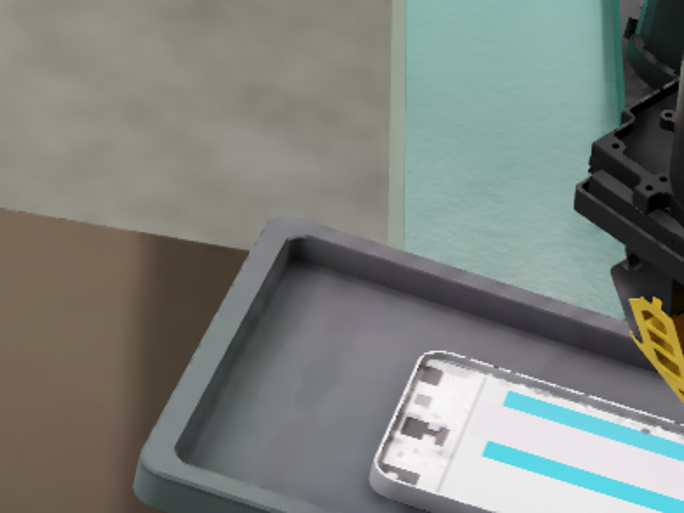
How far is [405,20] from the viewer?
76.32 inches

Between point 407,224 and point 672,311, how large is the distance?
0.215 m

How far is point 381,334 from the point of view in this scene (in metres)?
1.761

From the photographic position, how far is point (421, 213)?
6.013 ft

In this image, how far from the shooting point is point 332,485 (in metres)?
1.688

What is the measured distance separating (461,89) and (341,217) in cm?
131.6

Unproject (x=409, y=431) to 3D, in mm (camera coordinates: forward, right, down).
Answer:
(1710, 21, 55)

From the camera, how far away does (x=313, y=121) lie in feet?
10.821

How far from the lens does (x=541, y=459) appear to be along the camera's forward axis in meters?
1.711

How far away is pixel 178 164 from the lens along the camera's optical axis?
3.230 meters

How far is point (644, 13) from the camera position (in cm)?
190.3

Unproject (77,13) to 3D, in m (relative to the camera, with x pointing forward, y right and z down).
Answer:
(3.347, -0.162, -0.149)

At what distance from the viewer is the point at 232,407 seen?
171.2cm

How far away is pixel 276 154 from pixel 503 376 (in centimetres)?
152.2

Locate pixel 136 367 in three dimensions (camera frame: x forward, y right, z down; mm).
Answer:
(2181, -82, 44)

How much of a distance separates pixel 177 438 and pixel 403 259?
139mm

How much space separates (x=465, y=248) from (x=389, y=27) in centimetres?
159.1
